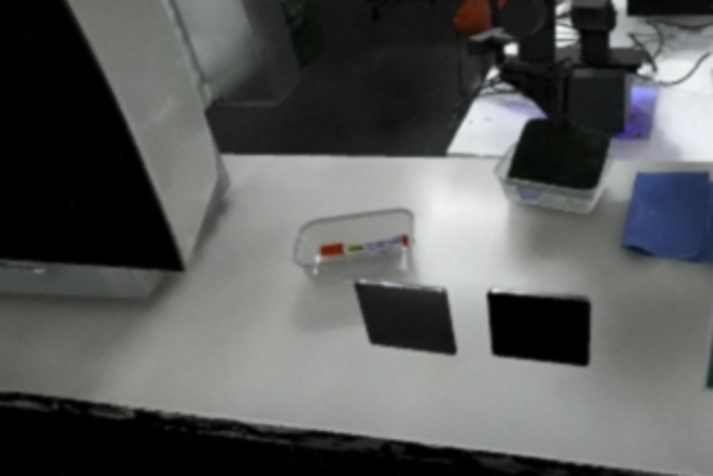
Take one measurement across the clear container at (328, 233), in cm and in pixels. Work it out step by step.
Real span ≈ 18.4 cm
Edges: (293, 256), (415, 239)
Span in pixels = √((415 - 293)² + (256 - 239)²) = 123 px
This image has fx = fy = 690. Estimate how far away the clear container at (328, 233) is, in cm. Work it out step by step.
Depth = focal length · real span / span in pixels = 690 · 18.4 / 123 = 103.2 cm
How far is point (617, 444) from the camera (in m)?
0.739
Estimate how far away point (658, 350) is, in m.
0.832
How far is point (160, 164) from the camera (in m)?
0.620
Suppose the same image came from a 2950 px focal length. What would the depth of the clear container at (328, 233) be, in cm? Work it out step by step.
Depth = focal length · real span / span in pixels = 2950 · 18.4 / 123 = 441.3 cm
